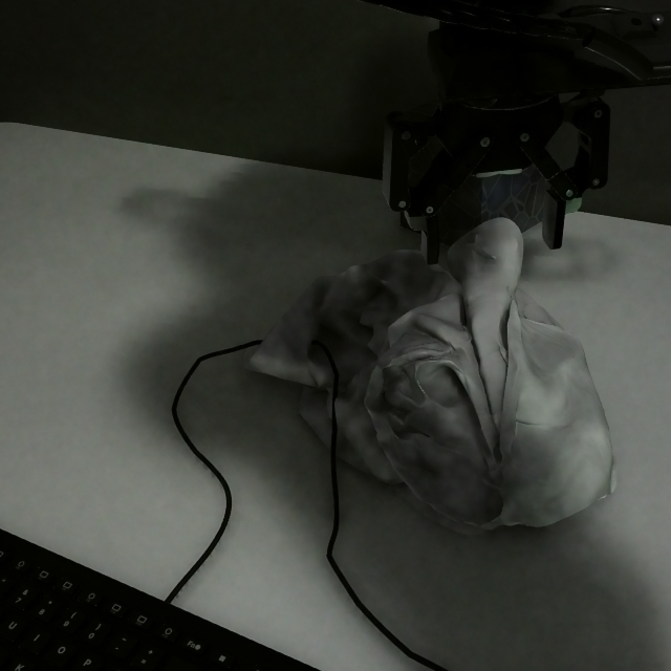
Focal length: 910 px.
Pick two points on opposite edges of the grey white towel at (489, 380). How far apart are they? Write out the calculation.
Real size ≈ 20.2 cm
Endpoints: (320, 439), (583, 349)
Apparent size = √((583 - 320)² + (439 - 349)²) = 278 px
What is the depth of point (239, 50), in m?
1.07
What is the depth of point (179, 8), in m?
1.08
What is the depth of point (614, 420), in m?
0.68
